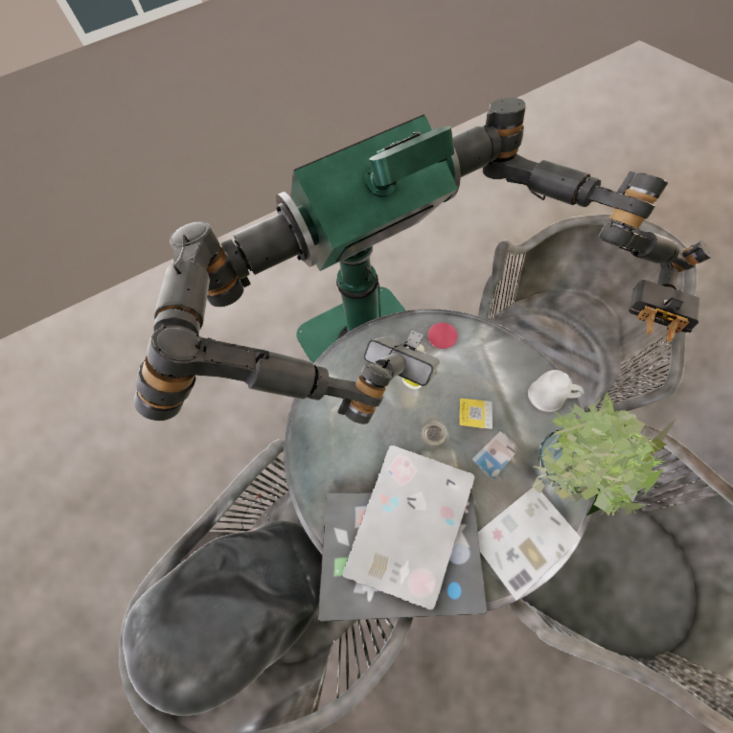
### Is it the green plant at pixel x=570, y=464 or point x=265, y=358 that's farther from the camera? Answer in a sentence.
The green plant at pixel x=570, y=464 is further away.

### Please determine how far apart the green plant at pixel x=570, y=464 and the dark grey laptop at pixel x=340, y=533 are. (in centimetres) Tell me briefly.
Straight line: 53.8 cm.

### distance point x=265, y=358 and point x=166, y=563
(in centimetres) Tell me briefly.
About 62.1 cm, straight-line.

